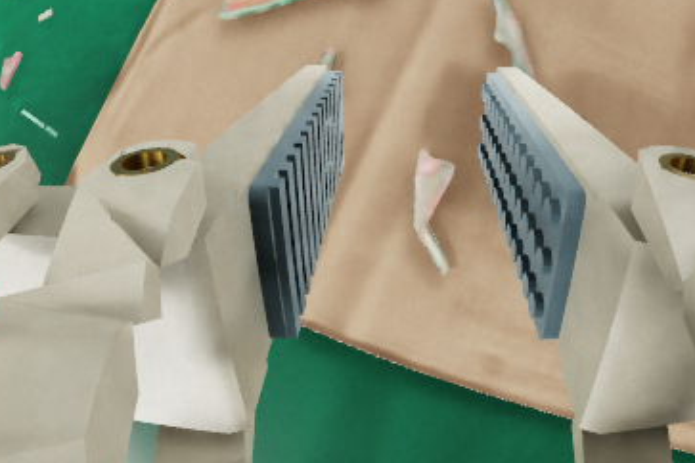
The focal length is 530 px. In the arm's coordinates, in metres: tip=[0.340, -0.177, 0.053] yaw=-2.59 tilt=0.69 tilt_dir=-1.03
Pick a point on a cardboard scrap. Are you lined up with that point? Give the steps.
Cardboard scrap: at (425, 203)
Going straight down, the gripper lands at: (408, 176)
Gap right in the picture ≈ 0.005 m
Gap up in the picture ≈ -0.008 m
Picture right, in the arm's axes = (cos(yaw), sin(yaw)) = (cos(-2.59), sin(-2.59)) = (-0.852, -0.524)
Picture up, in the arm's axes = (-sin(yaw), cos(yaw)) = (0.524, -0.852)
Move = gap right · picture right + gap up · picture up = 0.005 · (-0.852, -0.524) + (-0.008) · (0.524, -0.852) = (-0.008, 0.004) m
New position = tip + move = (0.340, -0.177) + (-0.008, 0.004) = (0.332, -0.173) m
Distance to move = √((-0.008)² + 0.004²) = 0.009 m
Lined up (within 0.02 m)? 0.009 < 0.02, so yes
